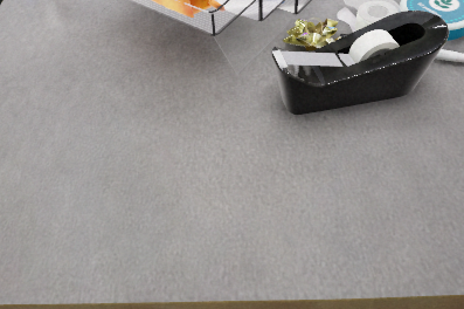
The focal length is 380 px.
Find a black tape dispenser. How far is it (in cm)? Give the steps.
Pixel: (306, 73)
Endpoints: (279, 88), (446, 41)
Size in pixels = sqrt((446 - 279)^2 + (88 - 41)^2) = 173 px
Actual size ≈ 15.0 cm
Distance from the camera = focal length * actual size / size in pixels = 380 * 15.0 / 173 = 32.9 cm
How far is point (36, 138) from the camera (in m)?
0.42
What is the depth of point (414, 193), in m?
0.32
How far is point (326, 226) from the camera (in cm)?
30.9
